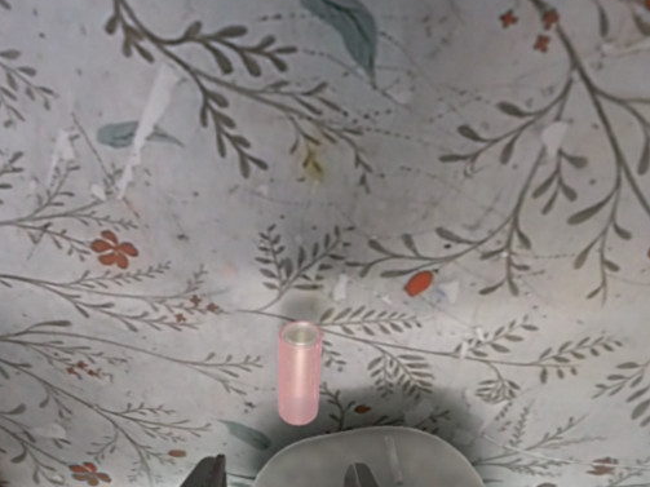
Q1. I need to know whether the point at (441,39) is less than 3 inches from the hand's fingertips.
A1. No

